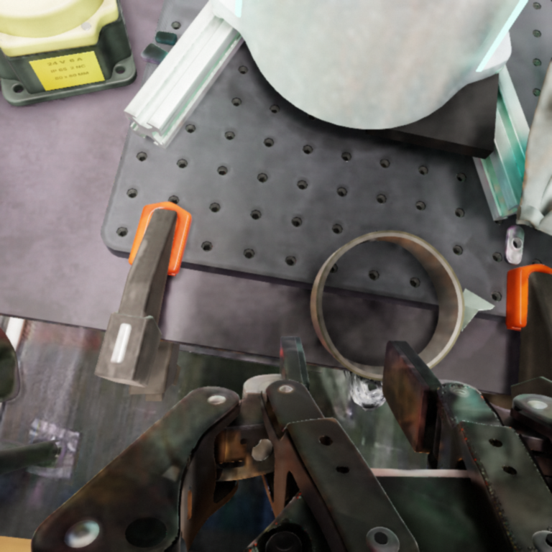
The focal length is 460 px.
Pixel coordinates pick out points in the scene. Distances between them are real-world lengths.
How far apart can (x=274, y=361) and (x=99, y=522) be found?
94.7cm

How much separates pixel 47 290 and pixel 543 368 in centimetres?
28.4

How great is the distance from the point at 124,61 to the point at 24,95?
0.224ft

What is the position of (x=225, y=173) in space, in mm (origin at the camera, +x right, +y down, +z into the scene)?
(-32, -65, 293)

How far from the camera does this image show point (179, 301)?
276 millimetres

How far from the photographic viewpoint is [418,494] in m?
0.087

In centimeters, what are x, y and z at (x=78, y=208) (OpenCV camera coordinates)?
(-12.3, -4.2, 28.7)

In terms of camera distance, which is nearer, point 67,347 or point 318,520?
point 318,520

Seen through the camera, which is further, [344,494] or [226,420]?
[226,420]

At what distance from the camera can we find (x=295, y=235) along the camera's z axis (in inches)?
11.01

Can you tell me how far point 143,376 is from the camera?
232mm

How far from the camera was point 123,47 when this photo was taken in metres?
0.300

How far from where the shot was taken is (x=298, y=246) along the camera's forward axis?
278 mm

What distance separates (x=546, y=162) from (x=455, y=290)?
8.1 cm

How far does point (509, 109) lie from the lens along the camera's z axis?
28.5 cm

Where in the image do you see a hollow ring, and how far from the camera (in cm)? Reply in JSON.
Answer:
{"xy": [461, 303], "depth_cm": 25.1}

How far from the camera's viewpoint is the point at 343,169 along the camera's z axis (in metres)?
0.294

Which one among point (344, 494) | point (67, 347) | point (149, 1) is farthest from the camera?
point (67, 347)

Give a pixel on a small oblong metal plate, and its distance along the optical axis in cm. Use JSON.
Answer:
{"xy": [510, 258], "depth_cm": 28.3}
